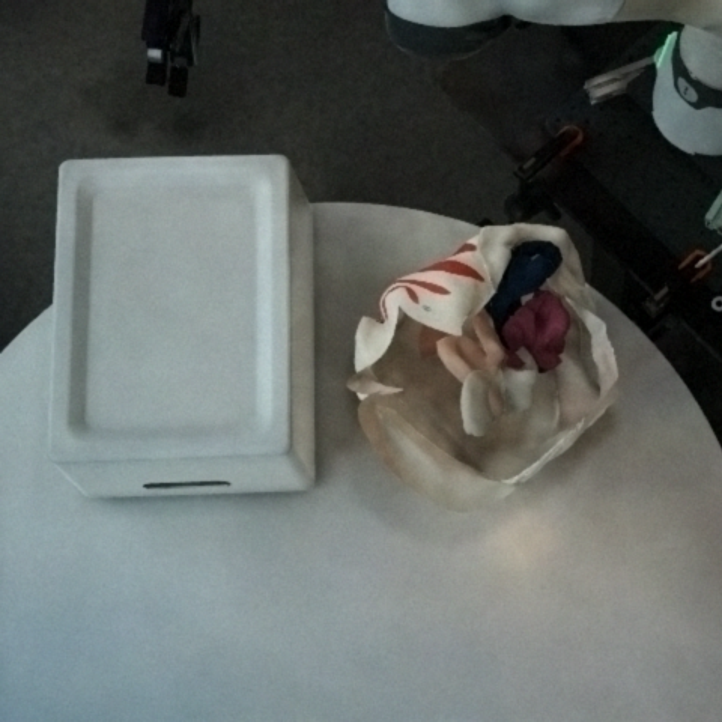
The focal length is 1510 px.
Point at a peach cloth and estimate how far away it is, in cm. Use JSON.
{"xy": [458, 354], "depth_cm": 166.1}
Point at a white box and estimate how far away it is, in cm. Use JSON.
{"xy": [164, 394], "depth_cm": 166.1}
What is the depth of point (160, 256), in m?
1.709
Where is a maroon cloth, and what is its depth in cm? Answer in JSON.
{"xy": [545, 330], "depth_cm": 168.8}
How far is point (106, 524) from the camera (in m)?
1.772
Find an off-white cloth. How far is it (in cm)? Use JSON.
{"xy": [474, 415], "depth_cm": 163.7}
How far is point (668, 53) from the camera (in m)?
1.781
